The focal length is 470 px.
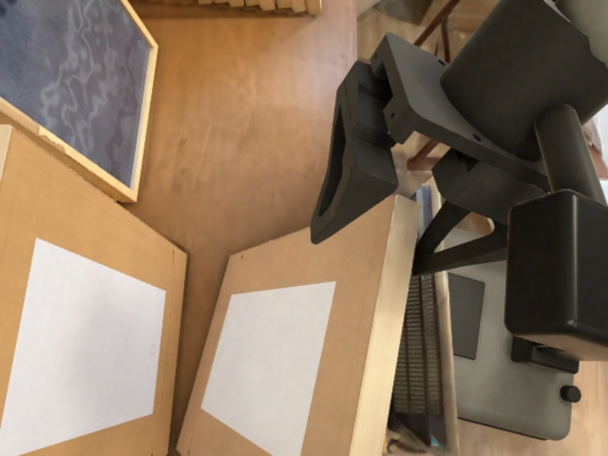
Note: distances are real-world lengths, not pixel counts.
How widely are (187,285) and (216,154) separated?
0.162m

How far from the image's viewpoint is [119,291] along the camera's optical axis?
1.177 feet

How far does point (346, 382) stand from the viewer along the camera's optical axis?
0.820 ft

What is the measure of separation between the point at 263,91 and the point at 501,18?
1.515 ft

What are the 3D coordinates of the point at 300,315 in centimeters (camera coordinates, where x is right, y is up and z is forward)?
(-0.2, -6.1, 32.4)

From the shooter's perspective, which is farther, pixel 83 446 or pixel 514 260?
pixel 83 446

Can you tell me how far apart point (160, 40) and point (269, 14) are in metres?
0.150

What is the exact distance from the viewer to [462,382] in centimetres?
113.9

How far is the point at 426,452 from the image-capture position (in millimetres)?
795

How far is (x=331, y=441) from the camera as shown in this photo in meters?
0.244

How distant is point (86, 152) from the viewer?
0.449 meters

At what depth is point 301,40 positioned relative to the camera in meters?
0.632

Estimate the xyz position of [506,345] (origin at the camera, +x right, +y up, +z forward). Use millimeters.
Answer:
(511, -296, 1182)

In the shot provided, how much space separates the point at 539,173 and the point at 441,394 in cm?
70.3

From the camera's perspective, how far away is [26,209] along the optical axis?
248 millimetres

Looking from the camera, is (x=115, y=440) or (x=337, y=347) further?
(x=115, y=440)

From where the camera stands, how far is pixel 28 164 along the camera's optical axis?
250 millimetres

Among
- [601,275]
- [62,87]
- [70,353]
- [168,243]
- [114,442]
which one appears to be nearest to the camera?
[601,275]

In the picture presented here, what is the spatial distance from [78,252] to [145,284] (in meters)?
0.115

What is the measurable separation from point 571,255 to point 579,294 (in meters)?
0.010

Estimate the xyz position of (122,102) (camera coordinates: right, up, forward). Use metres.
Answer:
(-0.199, 0.138, 0.513)

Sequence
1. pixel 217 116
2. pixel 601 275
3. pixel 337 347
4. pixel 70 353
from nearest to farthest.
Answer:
1. pixel 601 275
2. pixel 337 347
3. pixel 70 353
4. pixel 217 116
